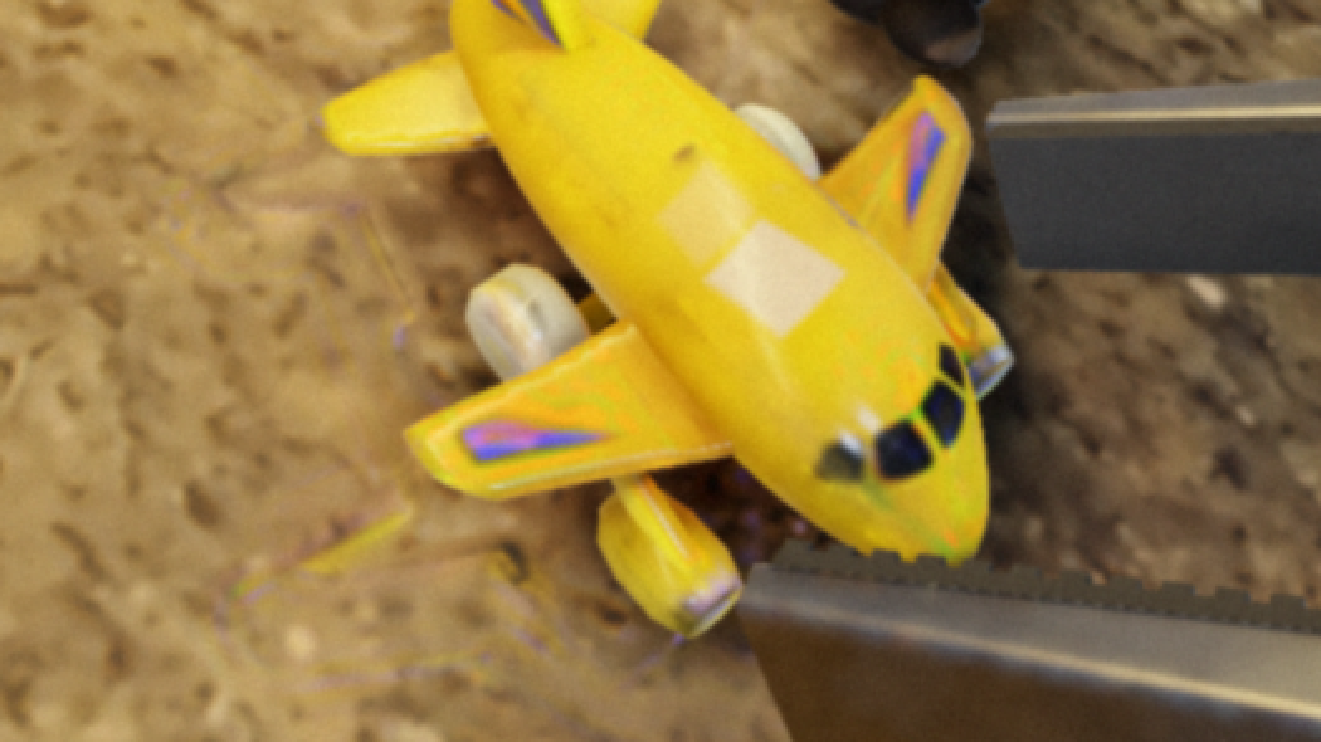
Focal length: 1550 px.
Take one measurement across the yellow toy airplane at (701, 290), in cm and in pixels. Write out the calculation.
Actual size ≈ 12.2 cm
Opposite edges: (375, 80), (988, 475)
Size in pixels = √((988 - 375)² + (475 - 80)²) = 729 px
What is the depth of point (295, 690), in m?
0.24
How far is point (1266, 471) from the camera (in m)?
0.29
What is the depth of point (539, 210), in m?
0.25
